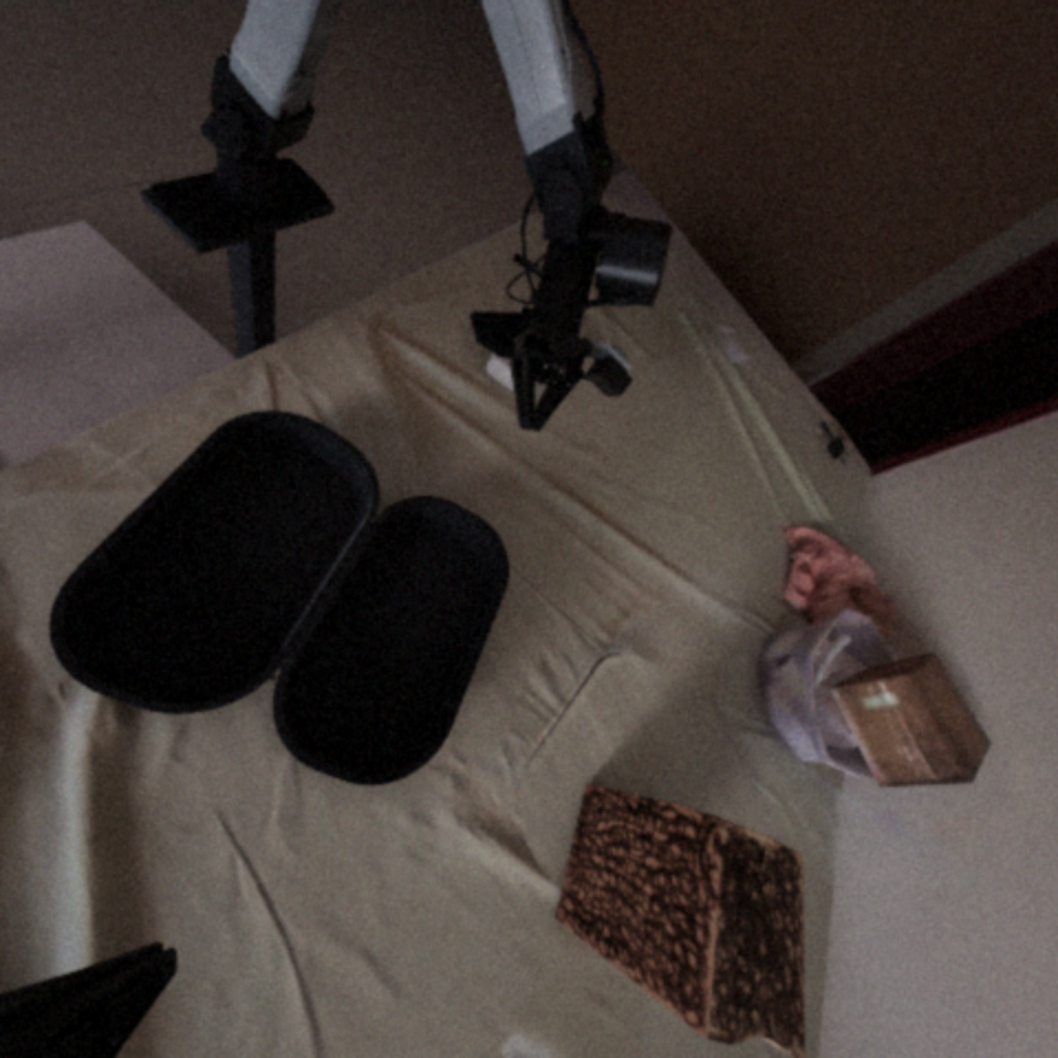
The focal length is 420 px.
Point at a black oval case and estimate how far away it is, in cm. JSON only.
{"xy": [296, 503], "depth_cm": 46.9}
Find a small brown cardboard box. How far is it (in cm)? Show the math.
Position in the image: (902, 728)
Edges: (884, 663), (944, 784)
Size in the image = sqrt((944 - 884)^2 + (784 - 663)^2) = 135 px
True size: about 20.5 cm
Distance from the camera = focal length * true size / size in the image = 420 * 20.5 / 135 = 63.8 cm
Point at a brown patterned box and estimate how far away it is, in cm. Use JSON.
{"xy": [660, 880], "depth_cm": 40.0}
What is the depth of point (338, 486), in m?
0.499
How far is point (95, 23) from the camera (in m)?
1.090
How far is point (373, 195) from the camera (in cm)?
137.7
